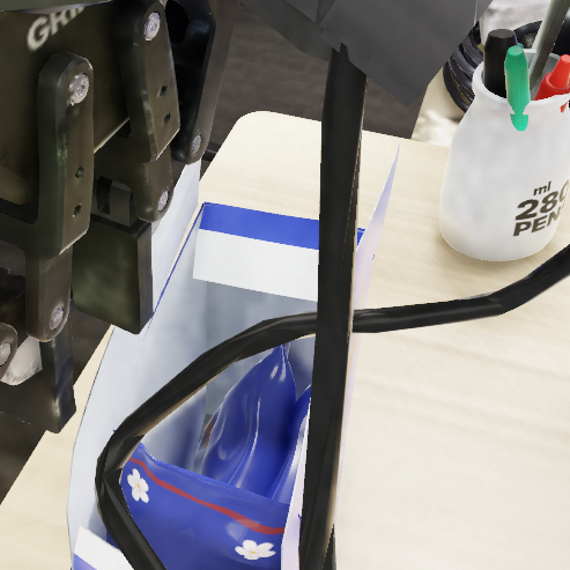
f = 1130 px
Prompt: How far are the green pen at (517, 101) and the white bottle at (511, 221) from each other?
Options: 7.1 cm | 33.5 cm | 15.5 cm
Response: 7.1 cm

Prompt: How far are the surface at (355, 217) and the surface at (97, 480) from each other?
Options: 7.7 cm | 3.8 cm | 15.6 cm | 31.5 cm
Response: 7.7 cm

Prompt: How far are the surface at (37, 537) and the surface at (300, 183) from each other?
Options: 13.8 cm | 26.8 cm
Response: 26.8 cm

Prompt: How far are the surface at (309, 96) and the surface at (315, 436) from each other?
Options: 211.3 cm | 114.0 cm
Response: 211.3 cm

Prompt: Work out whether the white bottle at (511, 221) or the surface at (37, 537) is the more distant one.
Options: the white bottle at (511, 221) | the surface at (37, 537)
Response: the white bottle at (511, 221)

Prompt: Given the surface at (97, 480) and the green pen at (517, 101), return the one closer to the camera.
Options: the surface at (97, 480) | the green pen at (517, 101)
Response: the surface at (97, 480)

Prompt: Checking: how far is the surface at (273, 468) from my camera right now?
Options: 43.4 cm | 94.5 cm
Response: 43.4 cm

